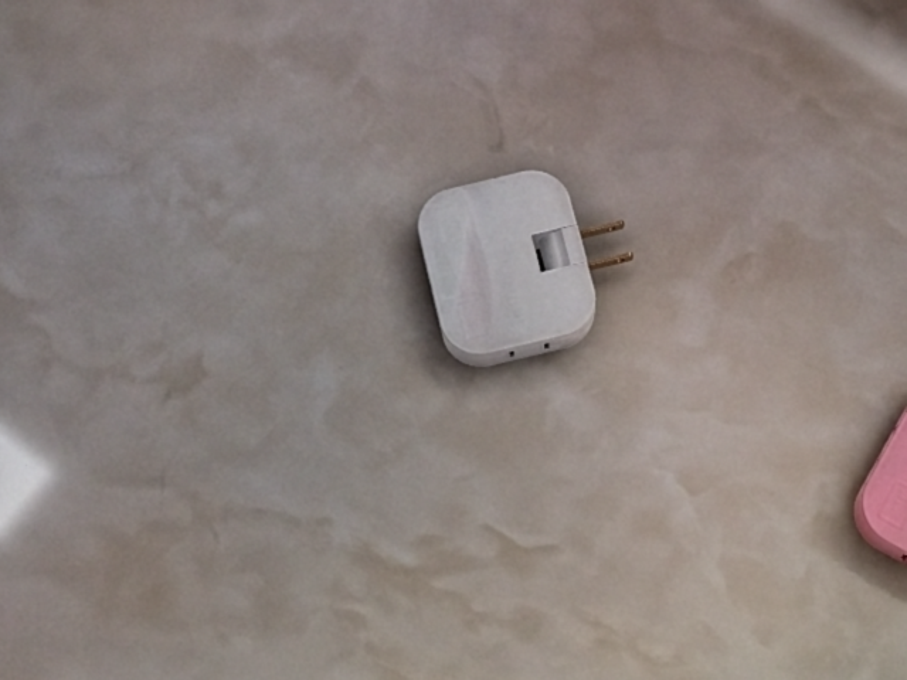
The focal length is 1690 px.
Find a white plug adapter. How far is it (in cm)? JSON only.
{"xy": [517, 310], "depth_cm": 60.1}
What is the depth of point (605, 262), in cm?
61.0
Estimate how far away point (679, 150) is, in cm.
63.0
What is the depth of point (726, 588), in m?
0.581
